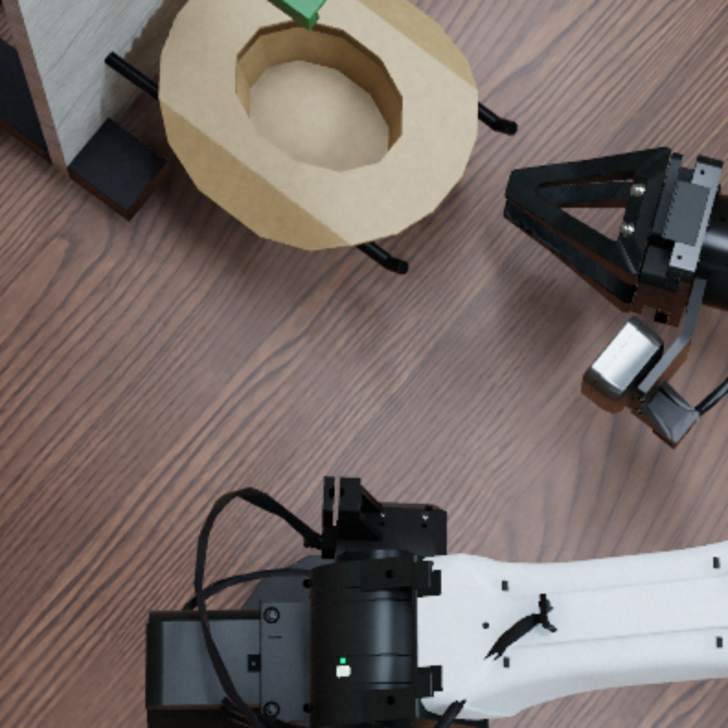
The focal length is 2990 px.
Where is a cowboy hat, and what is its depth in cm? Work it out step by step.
Location: (388, 111)
Opposite edges: (162, 115), (477, 102)
Apparent size = √((477 − 162)² + (115 − 102)²) = 315 px
True size ≈ 16.0 cm
Depth = focal length × true size ÷ apparent size = 2990 × 16.0 ÷ 315 = 151.9 cm
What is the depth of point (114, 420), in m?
1.58
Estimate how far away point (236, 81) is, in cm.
152.7
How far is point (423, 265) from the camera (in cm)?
161.3
